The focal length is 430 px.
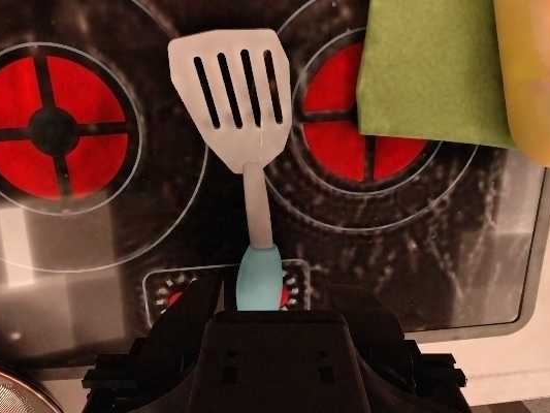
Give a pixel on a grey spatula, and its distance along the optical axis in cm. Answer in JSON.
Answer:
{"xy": [253, 289], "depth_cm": 16.9}

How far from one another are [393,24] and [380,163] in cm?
5.0

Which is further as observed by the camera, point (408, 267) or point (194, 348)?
point (408, 267)

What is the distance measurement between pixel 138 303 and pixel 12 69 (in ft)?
0.32

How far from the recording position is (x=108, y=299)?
6.77 inches

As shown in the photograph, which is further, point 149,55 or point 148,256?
point 148,256

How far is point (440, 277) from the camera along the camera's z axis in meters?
0.19

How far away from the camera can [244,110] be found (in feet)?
0.48

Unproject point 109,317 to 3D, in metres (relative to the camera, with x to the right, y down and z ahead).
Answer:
(-0.068, 0.046, 0.174)

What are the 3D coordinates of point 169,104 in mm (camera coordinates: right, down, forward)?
(-37, -36, 151)

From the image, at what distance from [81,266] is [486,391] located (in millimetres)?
204

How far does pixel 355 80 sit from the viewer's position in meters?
0.16

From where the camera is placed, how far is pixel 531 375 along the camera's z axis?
219 millimetres

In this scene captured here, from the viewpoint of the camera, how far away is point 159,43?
144 mm

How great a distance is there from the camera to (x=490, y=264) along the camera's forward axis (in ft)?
0.62

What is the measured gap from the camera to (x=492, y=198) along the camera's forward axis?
17.9 cm

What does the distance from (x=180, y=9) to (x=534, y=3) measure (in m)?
0.11

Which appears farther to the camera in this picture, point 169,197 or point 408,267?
point 408,267
